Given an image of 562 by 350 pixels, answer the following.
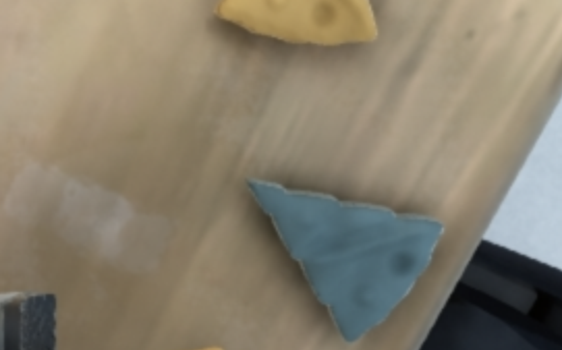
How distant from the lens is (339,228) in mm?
215

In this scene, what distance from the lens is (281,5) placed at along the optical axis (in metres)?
0.202

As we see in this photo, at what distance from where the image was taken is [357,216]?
21.6 cm

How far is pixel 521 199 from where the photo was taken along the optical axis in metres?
0.669

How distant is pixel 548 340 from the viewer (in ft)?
2.622
